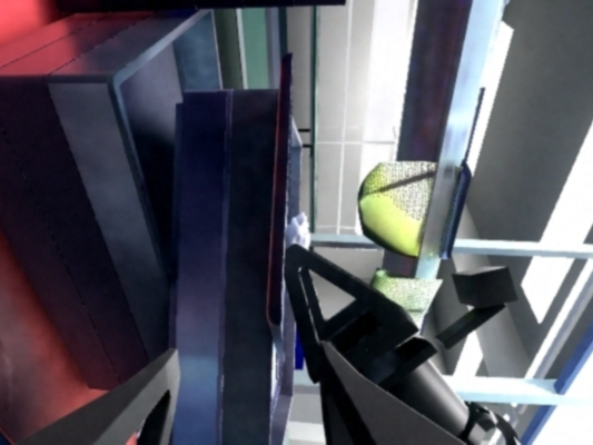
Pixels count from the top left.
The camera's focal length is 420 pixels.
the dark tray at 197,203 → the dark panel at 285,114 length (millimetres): 104
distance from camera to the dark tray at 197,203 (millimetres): 293
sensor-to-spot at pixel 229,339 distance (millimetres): 292
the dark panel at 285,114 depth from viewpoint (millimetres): 223
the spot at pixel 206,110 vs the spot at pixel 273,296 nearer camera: spot at pixel 273,296
